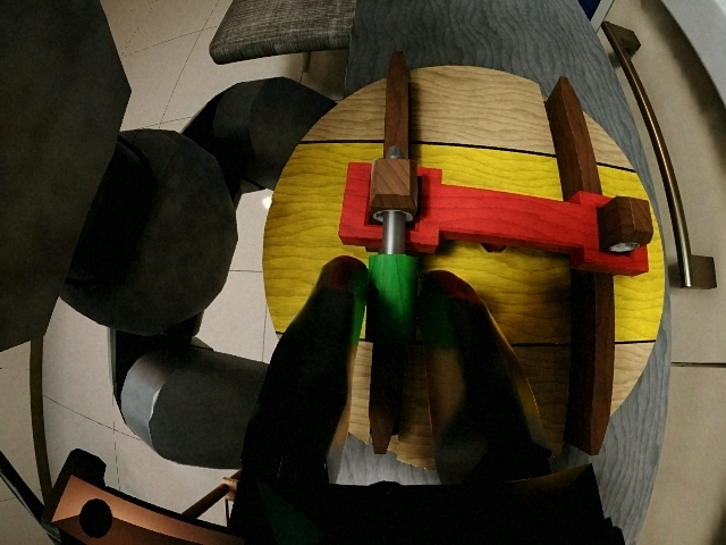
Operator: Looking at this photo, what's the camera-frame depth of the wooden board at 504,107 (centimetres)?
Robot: 14.6 cm.
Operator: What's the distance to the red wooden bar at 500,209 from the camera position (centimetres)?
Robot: 10.6 cm.
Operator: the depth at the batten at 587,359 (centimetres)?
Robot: 10.9 cm.
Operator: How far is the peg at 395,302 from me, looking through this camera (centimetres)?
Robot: 9.3 cm.
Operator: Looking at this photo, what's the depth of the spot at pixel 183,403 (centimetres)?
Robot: 19.2 cm.
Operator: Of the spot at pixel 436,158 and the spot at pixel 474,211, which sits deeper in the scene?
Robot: The spot at pixel 436,158.
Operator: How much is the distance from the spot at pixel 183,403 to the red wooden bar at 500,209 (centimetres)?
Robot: 21.9 cm.
